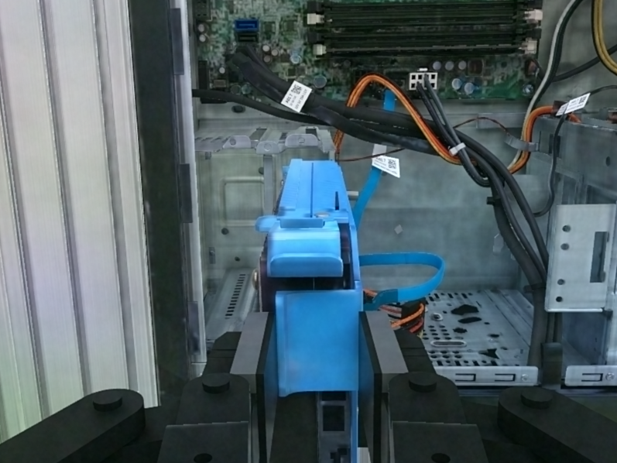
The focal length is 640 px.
Operator: How far is the blue data cable at (x=413, y=293) from the surface at (x=391, y=33)?
Robot: Best guess: 213 mm.
Operator: I want to know how far the blue data cable at (x=413, y=293) is from the camera.
Robot: Roughly 329 mm.
Operator: Camera distance of the surface at (x=391, y=33)?
Robot: Approximately 457 mm.
